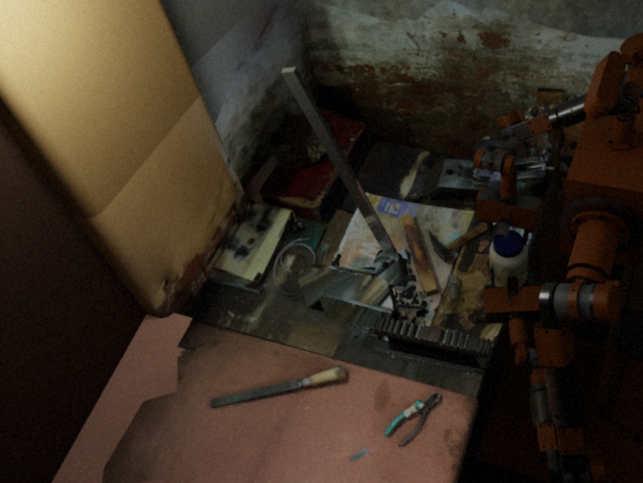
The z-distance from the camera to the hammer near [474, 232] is two hundred twenty-one centimetres.
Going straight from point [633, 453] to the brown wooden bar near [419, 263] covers one hundred seven centimetres.
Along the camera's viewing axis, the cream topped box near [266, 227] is two hundred thirty-nine centimetres out.
